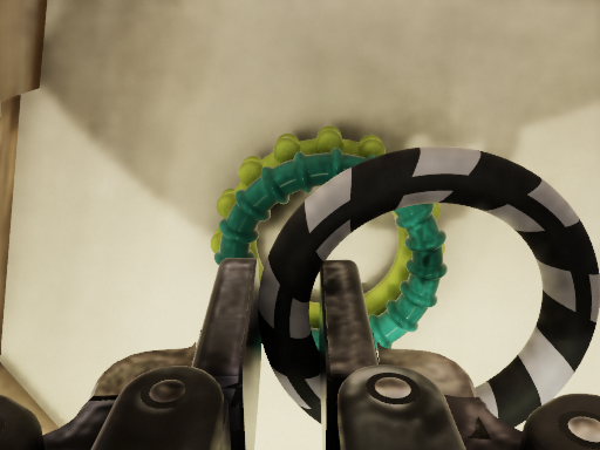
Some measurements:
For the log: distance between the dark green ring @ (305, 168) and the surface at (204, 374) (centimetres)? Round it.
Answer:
Around 9 cm, point to point.
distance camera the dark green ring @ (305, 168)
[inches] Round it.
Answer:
Roughly 6 in.
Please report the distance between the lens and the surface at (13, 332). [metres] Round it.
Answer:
The depth is 0.20 m.
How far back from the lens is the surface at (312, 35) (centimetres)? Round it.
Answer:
The depth is 16 cm.
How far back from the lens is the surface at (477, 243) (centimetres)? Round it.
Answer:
That's 18 cm.
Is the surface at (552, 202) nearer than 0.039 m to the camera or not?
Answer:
no
